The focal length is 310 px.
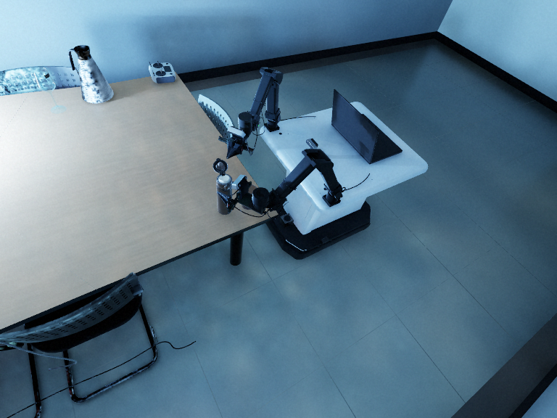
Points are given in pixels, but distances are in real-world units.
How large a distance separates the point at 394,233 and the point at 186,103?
177.7cm

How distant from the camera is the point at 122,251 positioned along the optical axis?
124.8 centimetres

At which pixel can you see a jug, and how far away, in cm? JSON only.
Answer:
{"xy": [90, 78], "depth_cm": 169.1}

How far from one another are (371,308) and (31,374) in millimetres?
1914

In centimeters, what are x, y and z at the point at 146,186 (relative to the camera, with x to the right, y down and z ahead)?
(-61.7, -10.7, 146.5)

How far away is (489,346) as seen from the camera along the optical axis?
6.529 ft

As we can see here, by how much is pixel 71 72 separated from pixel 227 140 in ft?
3.94

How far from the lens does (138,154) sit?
158.2 centimetres

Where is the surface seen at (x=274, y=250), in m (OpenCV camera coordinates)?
(-0.028, 0.295, 2.210)

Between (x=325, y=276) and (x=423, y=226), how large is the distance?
39.26 inches

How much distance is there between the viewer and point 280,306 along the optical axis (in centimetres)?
196.7

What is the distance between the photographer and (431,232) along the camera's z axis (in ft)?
8.23

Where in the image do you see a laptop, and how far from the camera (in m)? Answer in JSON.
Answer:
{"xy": [369, 133], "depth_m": 1.616}

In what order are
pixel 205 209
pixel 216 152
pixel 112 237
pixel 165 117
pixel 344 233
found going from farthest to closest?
pixel 344 233, pixel 165 117, pixel 216 152, pixel 205 209, pixel 112 237

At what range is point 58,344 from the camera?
4.237 ft

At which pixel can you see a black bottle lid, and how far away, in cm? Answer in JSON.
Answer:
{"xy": [225, 179], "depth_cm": 127.3}

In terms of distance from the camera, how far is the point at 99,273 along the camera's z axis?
1.18 metres

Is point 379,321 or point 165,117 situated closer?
point 165,117

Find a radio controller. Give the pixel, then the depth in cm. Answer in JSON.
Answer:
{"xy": [163, 71], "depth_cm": 198.3}

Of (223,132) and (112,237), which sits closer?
(112,237)

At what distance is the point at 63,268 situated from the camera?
3.853 feet
